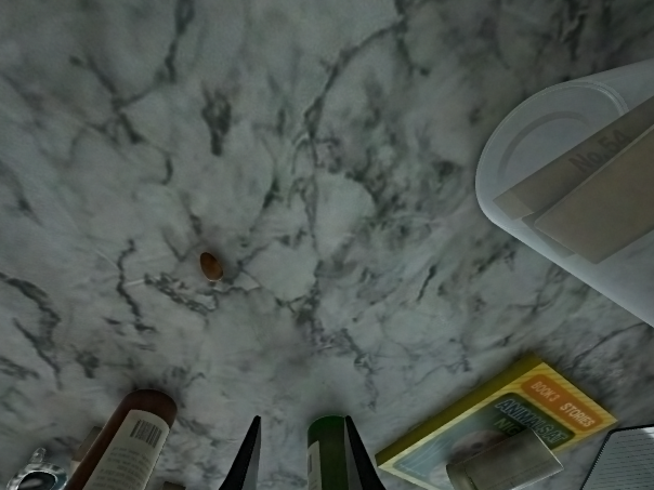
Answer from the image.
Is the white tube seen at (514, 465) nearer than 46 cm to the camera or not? yep
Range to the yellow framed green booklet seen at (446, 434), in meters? ~0.258 m
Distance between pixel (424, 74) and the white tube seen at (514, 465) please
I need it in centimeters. ~32.1 cm
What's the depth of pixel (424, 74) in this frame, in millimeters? ~121 mm
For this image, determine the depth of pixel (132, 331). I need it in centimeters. ~17.6 cm
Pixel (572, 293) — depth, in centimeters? ~20.4 cm
